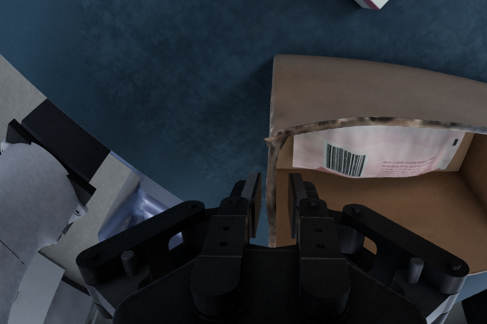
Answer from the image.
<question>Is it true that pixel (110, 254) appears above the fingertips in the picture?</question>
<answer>no</answer>
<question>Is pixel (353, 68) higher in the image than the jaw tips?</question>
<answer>yes</answer>
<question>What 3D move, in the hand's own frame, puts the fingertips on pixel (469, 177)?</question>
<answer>right by 22.4 cm, down by 3.2 cm, forward by 10.6 cm</answer>
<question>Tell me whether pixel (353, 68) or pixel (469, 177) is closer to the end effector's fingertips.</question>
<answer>pixel (353, 68)</answer>
